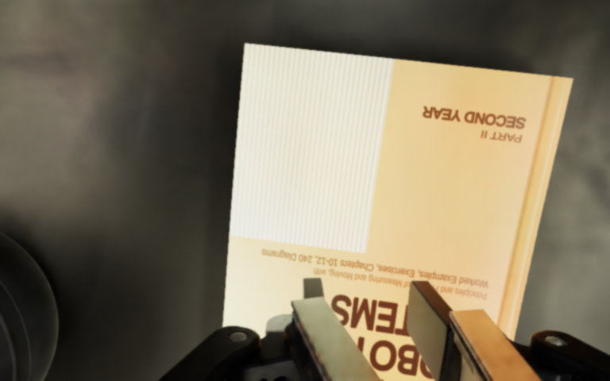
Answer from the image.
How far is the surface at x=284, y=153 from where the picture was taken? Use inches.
~10.2 in
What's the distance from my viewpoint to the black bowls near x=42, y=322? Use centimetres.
~28.8 cm
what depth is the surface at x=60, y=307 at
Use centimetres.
~34.2 cm
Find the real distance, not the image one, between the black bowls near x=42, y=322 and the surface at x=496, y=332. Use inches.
~11.6 in
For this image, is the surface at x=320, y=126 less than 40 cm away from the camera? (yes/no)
yes
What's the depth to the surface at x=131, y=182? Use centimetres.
~31.6 cm
